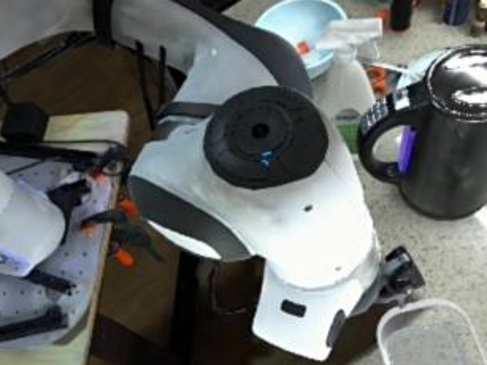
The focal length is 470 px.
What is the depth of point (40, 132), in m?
1.095
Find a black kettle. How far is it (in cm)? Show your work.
Pixel: (457, 165)
Endpoints: (406, 199), (479, 44)
Span in the image = sqrt((479 - 406)**2 + (199 - 44)**2) = 171 px
Real span ~ 24.8 cm
Depth = focal length * real span / span in the image = 470 * 24.8 / 171 = 68.2 cm
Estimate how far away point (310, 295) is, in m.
0.366
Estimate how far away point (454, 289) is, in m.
0.727
